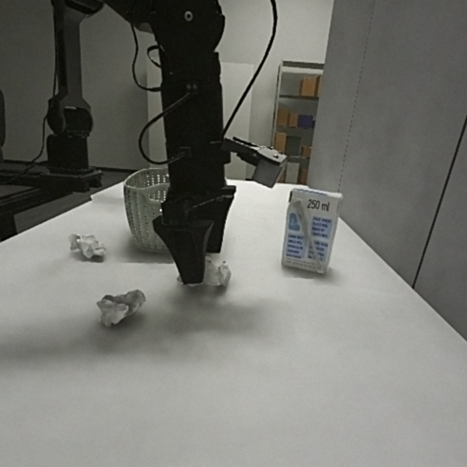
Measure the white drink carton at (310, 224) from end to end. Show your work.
Actual span: about 10.9 cm
Endpoints: (302, 268), (318, 190)
Span in the image = sqrt((318 - 302)^2 + (268 - 190)^2) = 80 px
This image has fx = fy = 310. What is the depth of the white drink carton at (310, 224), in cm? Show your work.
Distance = focal length * actual span / span in the image = 310 * 10.9 / 80 = 42.2 cm
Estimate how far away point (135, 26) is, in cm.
26.3
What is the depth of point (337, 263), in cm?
47.5
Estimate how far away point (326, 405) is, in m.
0.22
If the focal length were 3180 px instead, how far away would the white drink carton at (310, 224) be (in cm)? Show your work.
Distance = focal length * actual span / span in the image = 3180 * 10.9 / 80 = 433.3 cm
